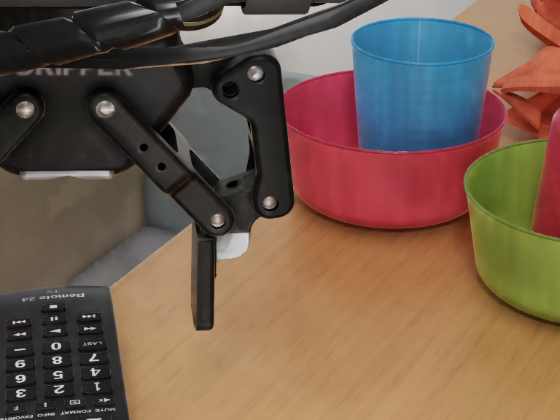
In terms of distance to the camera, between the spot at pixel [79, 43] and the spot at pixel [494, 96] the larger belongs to the spot at pixel [494, 96].
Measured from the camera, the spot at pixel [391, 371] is 60.3 cm away.
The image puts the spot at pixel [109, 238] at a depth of 121.9 cm.
